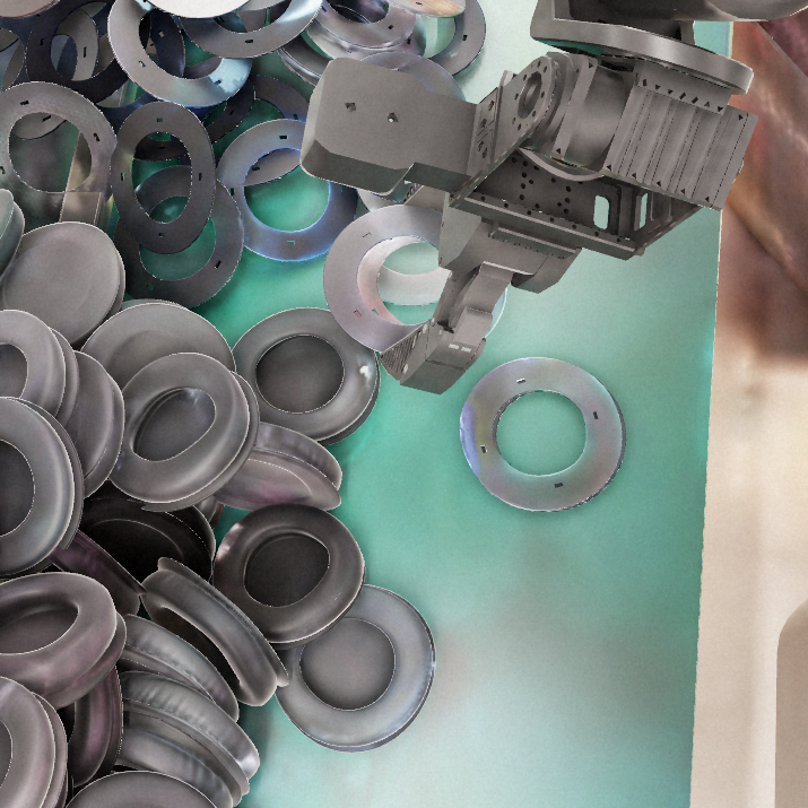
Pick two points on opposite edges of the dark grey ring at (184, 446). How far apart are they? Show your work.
Physical size ~ 9.4 cm
Opposite edges: (175, 510), (198, 353)
Apparent size = sqrt((198 - 175)**2 + (510 - 353)**2) = 159 px
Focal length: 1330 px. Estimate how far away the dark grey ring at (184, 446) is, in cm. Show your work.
Depth = focal length * physical size / apparent size = 1330 * 9.4 / 159 = 78.6 cm
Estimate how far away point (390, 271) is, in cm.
85.8
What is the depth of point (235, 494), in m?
0.806
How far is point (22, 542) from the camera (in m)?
0.696
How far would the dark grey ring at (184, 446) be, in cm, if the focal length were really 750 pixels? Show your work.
Depth = focal length * physical size / apparent size = 750 * 9.4 / 159 = 44.3 cm
